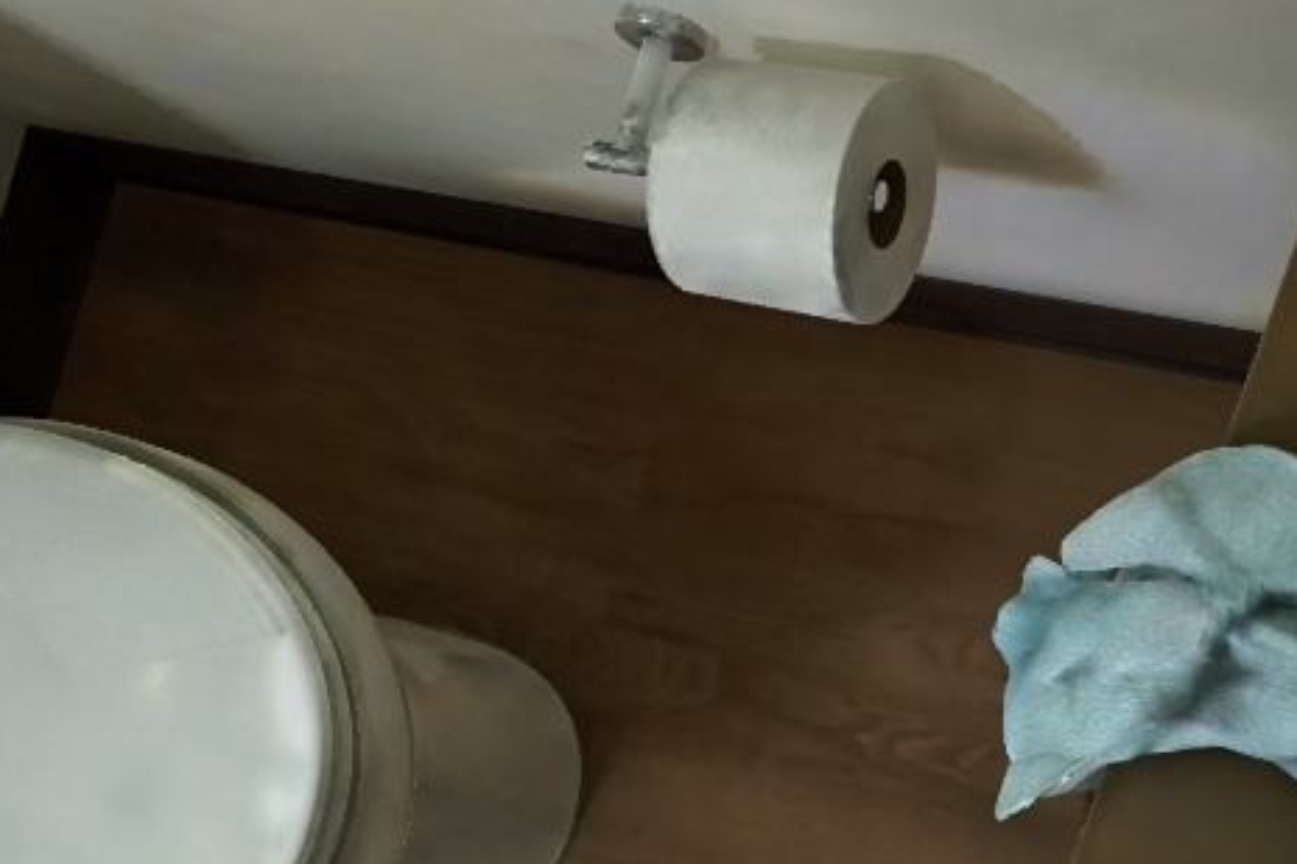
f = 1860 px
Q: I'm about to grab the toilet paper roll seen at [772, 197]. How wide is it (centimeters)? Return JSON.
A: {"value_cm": 15}
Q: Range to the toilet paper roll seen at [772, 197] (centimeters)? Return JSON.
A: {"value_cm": 89}
